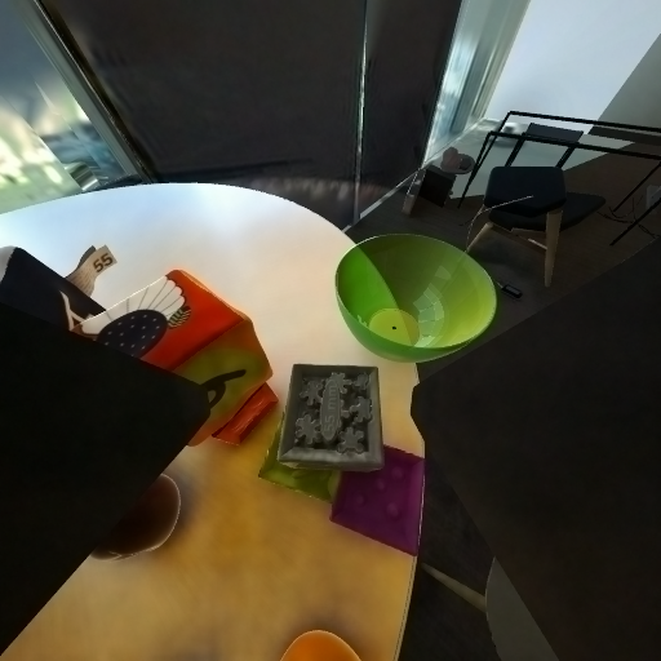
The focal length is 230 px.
Depth estimate for the purple block @ (377, 504), please. Answer in centimetres. Answer in JSON. -> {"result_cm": 15.1}
Depth estimate for the green bowl @ (416, 306), please. Answer in centimetres. Answer in JSON. -> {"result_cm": 29.7}
Depth estimate for the yellow green block @ (304, 482), please. Answer in centimetres. Answer in JSON. -> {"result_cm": 15.8}
Depth estimate for pixel (196, 575), please. Answer in centimetres. Answer in JSON. -> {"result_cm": 17.0}
